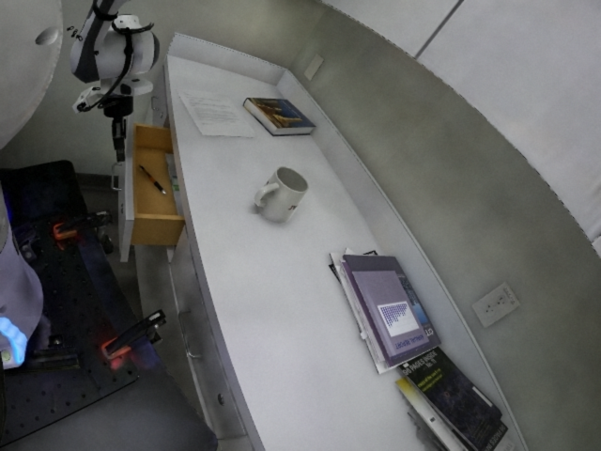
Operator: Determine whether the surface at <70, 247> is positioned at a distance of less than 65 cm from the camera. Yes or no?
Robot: yes
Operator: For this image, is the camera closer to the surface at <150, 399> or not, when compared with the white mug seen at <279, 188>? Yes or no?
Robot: yes
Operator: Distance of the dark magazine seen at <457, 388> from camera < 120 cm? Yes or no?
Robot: yes
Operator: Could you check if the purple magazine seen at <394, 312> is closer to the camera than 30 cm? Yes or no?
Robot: no
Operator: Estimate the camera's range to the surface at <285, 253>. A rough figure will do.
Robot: 68 cm
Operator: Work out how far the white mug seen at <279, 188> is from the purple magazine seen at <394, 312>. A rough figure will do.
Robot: 41 cm
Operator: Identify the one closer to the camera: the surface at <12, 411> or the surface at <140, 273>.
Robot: the surface at <12, 411>
